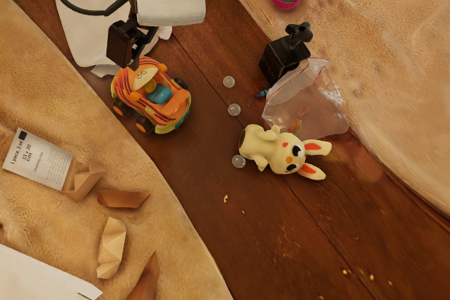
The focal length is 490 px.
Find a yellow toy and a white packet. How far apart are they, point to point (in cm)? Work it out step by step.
Yellow toy: pixel (252, 141), depth ≈ 69.9 cm
White packet: pixel (30, 154), depth ≈ 66.7 cm
Gap in the image plane ≈ 30.5 cm
Depth gap = 69.9 - 66.7 = 3.2 cm
Total distance = sqrt(gap in the image plane^2 + depth gap^2) = sqrt(30.5^2 + 3.2^2) = 30.7 cm
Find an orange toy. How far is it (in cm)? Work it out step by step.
Location: (149, 88)
Edge pixels: (118, 71), (183, 121)
Size in pixels = sqrt((183 - 118)^2 + (121 - 71)^2) = 82 px
Real size ≈ 11.9 cm
Depth = focal length * real size / size in pixels = 490 * 11.9 / 82 = 71.1 cm
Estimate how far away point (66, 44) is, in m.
0.776
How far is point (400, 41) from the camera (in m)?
0.878
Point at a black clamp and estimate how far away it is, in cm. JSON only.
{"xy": [274, 66], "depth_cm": 76.2}
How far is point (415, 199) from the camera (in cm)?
75.1
